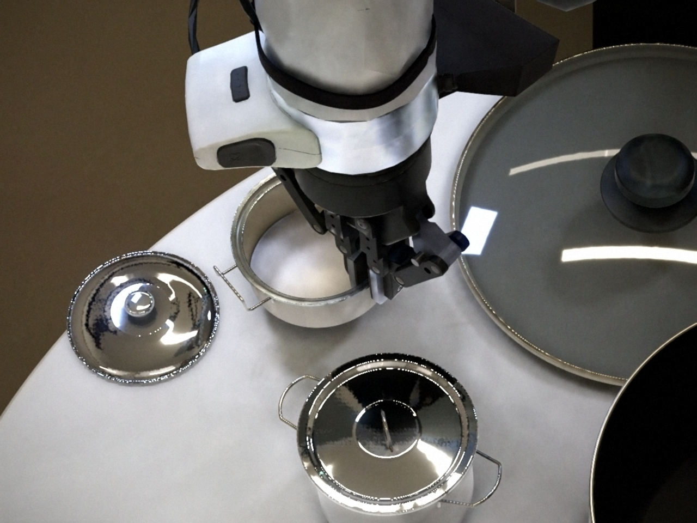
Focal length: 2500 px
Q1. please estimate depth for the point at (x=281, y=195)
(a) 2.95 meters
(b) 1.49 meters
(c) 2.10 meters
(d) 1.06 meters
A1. (b) 1.49 meters

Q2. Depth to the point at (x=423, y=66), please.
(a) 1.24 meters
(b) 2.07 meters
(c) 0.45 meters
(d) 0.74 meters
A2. (a) 1.24 meters

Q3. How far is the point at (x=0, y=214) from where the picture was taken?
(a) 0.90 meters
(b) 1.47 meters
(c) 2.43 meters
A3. (c) 2.43 meters

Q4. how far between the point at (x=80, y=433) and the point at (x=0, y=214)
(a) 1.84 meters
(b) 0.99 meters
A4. (b) 0.99 meters

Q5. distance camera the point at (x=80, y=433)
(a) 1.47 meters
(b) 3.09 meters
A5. (a) 1.47 meters

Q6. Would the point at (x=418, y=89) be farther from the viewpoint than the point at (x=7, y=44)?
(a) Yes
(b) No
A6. (b) No

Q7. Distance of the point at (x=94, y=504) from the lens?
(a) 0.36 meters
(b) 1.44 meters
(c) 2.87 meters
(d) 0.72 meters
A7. (b) 1.44 meters

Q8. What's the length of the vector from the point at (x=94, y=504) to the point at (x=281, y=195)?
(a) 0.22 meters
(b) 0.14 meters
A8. (a) 0.22 meters

